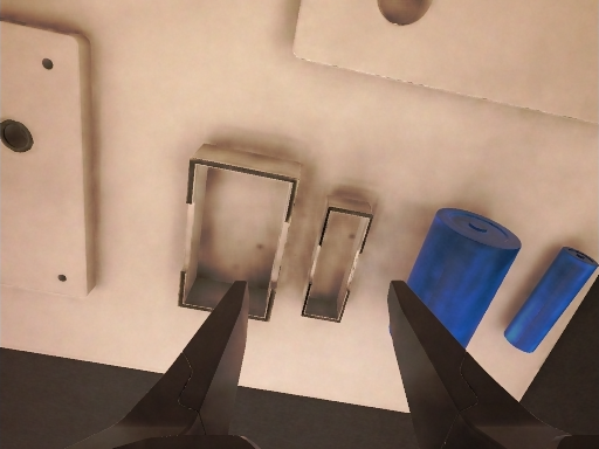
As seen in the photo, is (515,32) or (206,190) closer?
(515,32)

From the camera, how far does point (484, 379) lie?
0.315 feet

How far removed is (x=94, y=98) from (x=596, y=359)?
26.9 cm

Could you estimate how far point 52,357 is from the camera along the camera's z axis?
0.717 ft

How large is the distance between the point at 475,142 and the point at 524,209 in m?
0.038

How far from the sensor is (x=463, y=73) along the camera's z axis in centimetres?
13.3

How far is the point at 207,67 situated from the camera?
0.146 metres

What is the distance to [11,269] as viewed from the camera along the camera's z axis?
17.6 centimetres

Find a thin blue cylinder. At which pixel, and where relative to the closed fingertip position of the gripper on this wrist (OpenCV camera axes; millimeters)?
(525,325), offset (95, 23, 42)

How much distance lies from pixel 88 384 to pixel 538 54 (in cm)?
26.3

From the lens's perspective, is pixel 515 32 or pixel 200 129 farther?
pixel 200 129

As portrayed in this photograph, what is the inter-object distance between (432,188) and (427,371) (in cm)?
8.3

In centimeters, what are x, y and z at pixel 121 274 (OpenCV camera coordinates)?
(-8.3, 2.3, 18.6)

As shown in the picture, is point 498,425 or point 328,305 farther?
point 328,305

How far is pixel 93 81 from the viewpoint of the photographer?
0.489ft

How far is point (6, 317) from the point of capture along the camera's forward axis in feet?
0.650

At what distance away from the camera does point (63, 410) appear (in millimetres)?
237

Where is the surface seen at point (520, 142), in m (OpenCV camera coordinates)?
(0.086, -0.032, 0.156)
